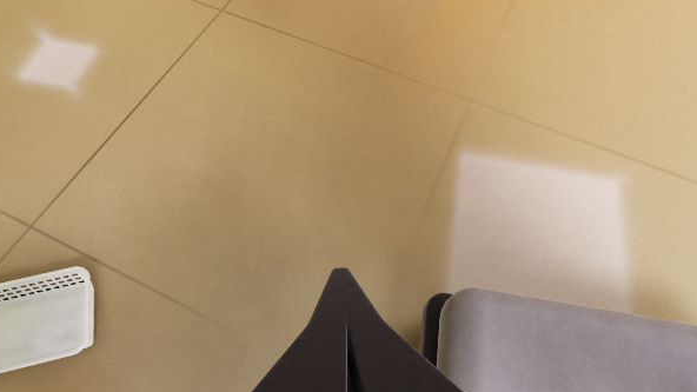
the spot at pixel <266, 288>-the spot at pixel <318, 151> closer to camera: The spot at pixel <266, 288>
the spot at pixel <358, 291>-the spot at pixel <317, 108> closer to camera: The spot at pixel <358, 291>
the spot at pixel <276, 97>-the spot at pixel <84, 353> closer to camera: The spot at pixel <84, 353>
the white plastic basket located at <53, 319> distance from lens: 60.5 cm
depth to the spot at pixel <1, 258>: 64.7 cm
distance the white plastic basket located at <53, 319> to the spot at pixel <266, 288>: 32.7 cm
